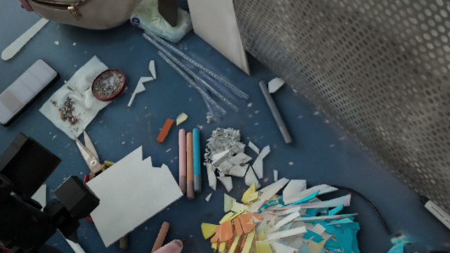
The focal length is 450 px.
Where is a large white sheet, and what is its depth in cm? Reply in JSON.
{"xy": [143, 186], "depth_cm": 75.5}
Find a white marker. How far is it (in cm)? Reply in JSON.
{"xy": [78, 249], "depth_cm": 75.2}
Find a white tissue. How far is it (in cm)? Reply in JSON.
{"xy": [69, 116], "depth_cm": 89.3}
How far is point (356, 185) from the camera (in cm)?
70.2
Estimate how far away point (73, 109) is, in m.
0.902
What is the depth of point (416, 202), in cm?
67.0
